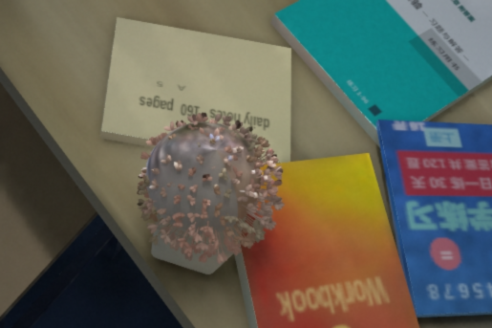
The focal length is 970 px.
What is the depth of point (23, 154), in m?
1.219
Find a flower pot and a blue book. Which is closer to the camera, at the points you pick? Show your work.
Flower pot: at (224, 164), depth ~ 77.9 cm
Blue book: at (475, 204), depth ~ 99.9 cm
Comparison: 77.9 < 99.9
Closer: flower pot
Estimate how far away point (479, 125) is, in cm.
104.9
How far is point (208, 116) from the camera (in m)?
0.967
